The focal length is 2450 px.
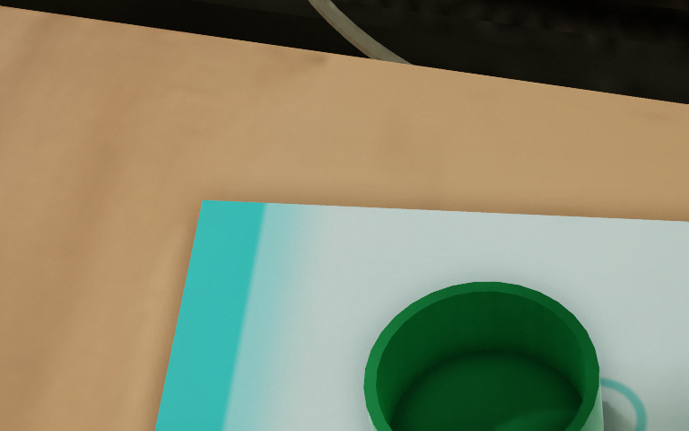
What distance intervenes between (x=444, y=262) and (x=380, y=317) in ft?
0.041

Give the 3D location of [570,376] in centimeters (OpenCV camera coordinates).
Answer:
(3.0, 2.2, 32.8)

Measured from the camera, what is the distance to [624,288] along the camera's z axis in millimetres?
339

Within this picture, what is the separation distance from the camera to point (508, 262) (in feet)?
1.128

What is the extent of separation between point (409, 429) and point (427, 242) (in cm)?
3.2

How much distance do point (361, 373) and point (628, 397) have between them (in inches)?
1.44

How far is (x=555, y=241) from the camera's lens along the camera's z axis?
0.345 m

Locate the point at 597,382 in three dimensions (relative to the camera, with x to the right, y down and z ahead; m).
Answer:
(0.032, 0.021, 0.312)

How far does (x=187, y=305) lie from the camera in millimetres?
346

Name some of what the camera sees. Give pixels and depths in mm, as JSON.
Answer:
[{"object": "white cable", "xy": [369, 48], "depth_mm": 537}]

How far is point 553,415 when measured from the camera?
32.6cm

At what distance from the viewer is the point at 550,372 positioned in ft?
1.082

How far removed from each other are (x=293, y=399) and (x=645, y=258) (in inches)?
2.08

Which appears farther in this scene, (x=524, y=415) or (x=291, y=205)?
(x=291, y=205)

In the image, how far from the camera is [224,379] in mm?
338

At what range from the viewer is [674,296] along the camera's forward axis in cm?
33.7
